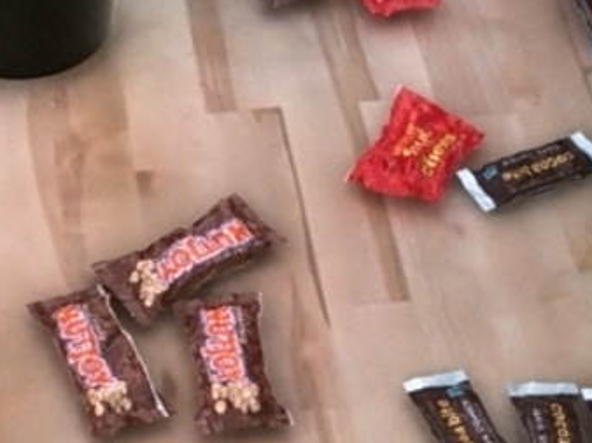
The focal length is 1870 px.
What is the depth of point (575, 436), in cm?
89.1
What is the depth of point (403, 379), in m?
0.937
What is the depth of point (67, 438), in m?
0.916
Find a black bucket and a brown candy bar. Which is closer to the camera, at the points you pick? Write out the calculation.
Black bucket: pixel (13, 2), depth ≈ 106.0 cm
Brown candy bar: pixel (97, 359), depth ≈ 92.8 cm
Depths: 92.8 < 106.0
Closer to the camera: brown candy bar
